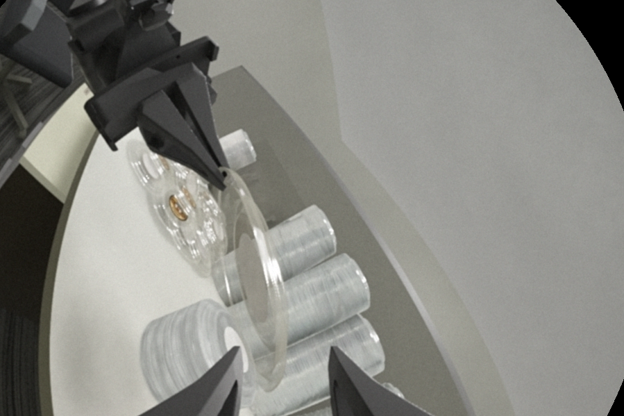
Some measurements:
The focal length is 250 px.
TCP to the spot at 163,37 along tool axis (mm): 63
the spot at 182,115 camera range (mm): 153
distance, fingertips to the spot at 144,55 (mm): 188
in-plane offset from the gripper axis to the spot at 182,115 (mm; count right and down as positive): (-73, -113)
